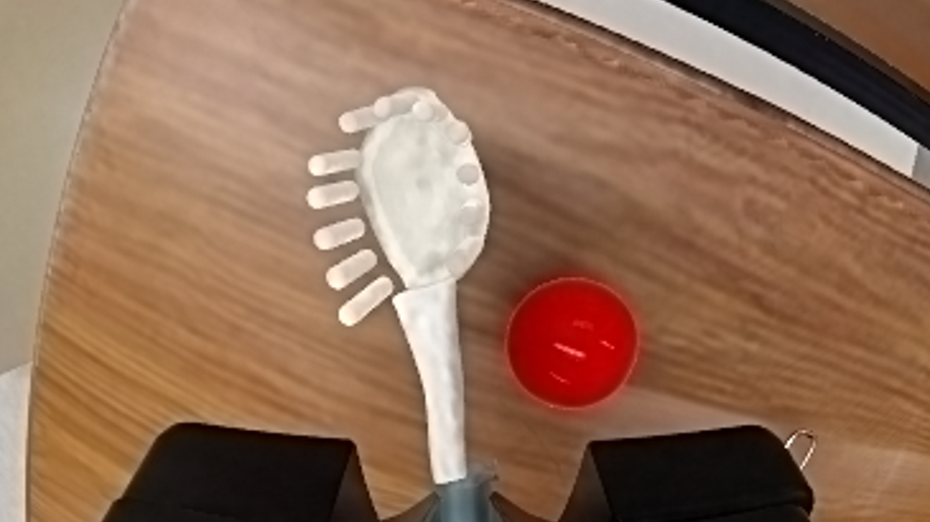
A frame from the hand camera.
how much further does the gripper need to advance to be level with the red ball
Approximately 3.8 cm.
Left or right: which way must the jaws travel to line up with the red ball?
The answer is right.
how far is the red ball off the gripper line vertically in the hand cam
Roughly 3.2 cm up.
